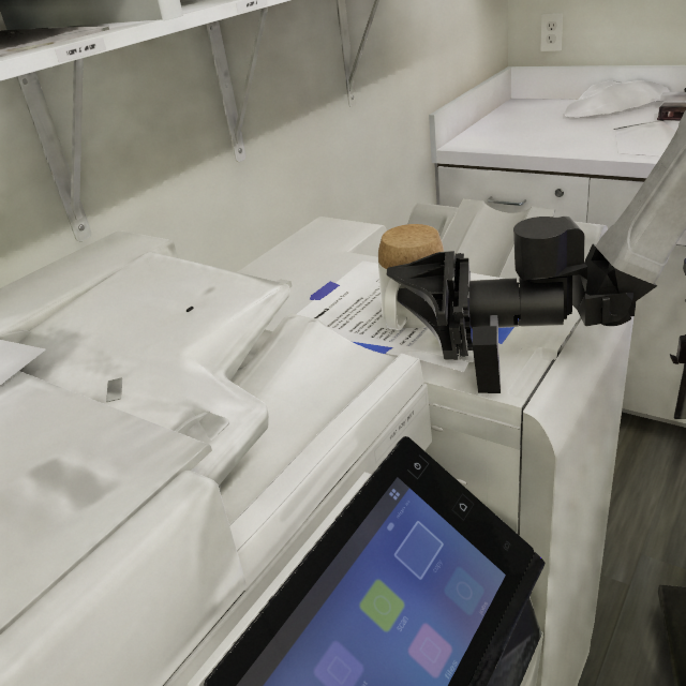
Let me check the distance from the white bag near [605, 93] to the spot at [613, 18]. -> 0.25 m
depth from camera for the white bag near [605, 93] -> 2.07 m
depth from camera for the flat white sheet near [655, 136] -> 1.84 m
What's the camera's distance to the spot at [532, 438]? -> 0.76 m
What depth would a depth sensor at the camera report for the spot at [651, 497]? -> 1.90 m
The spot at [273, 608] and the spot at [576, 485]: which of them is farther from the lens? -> The spot at [576, 485]
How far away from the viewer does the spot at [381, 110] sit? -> 1.74 m
